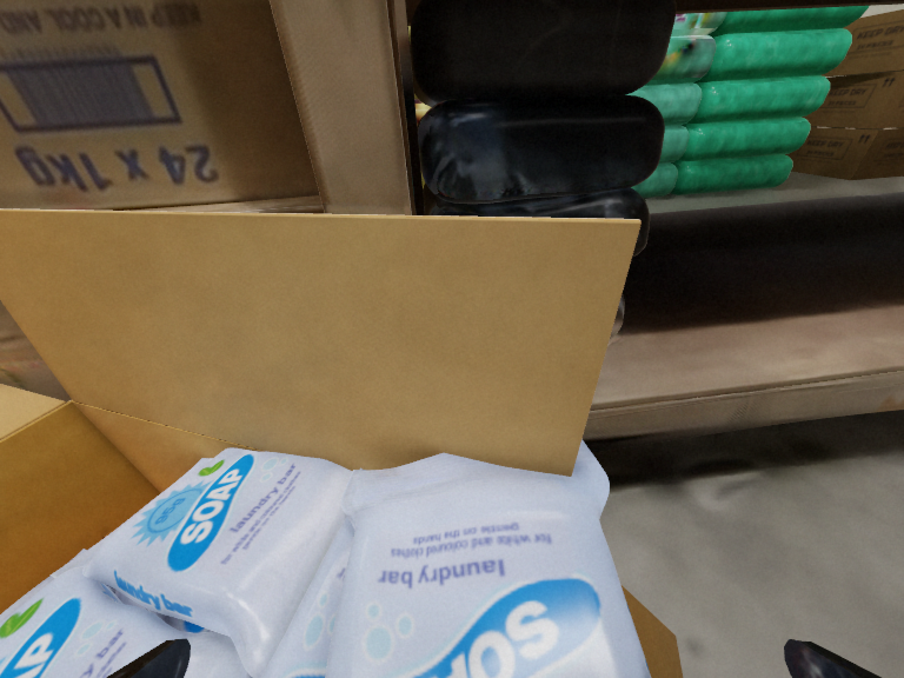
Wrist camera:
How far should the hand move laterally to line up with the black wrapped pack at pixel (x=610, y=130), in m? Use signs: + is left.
-0.114
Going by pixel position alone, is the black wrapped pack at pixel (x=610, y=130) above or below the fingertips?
above
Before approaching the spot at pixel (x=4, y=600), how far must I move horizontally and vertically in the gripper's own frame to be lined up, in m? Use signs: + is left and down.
[+0.298, +0.108]
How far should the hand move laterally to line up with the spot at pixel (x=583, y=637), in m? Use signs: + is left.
-0.028
